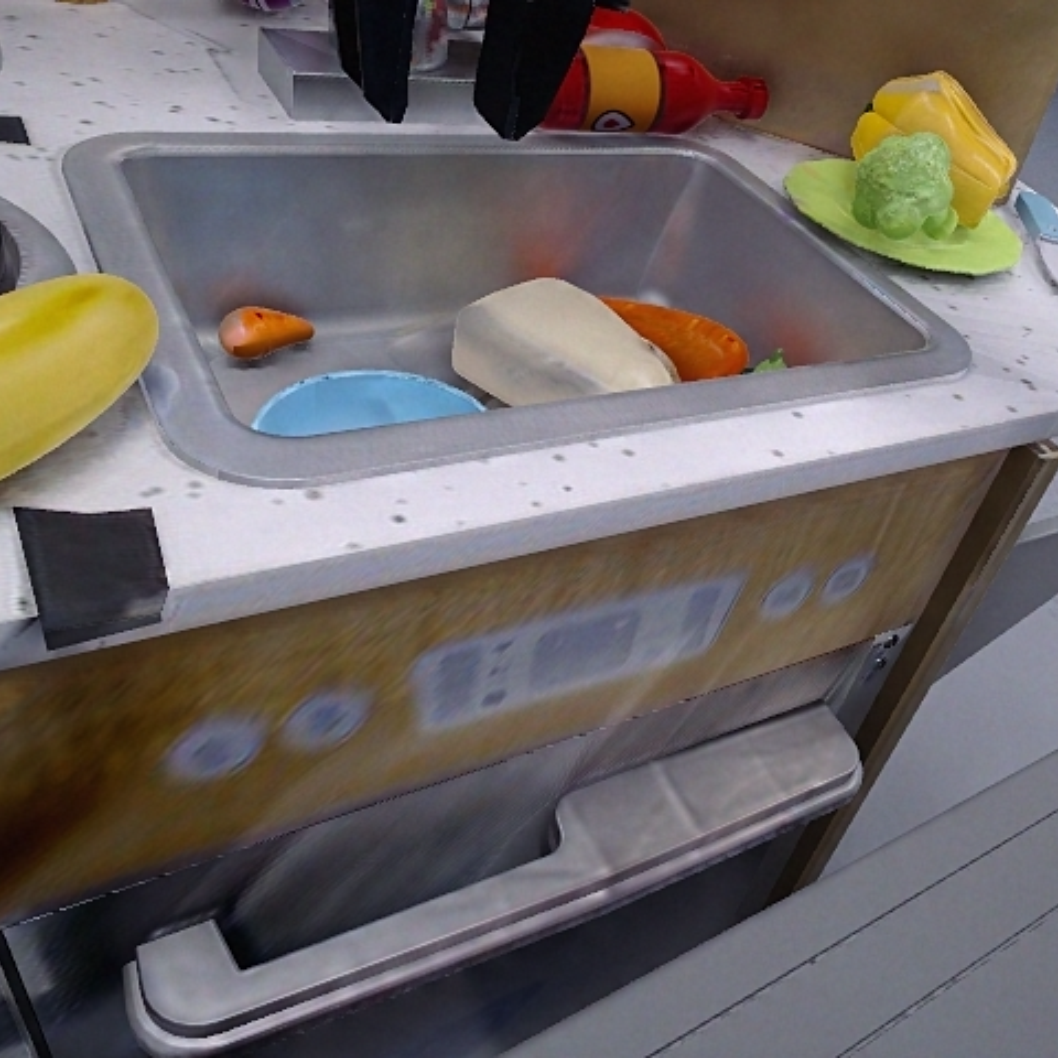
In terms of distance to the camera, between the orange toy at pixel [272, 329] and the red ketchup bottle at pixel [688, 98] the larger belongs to the red ketchup bottle.
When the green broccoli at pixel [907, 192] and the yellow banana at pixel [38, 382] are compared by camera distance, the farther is the green broccoli.
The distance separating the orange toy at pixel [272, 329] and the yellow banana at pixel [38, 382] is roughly 17.4 centimetres.
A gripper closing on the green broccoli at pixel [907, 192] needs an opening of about 3.6 centimetres.
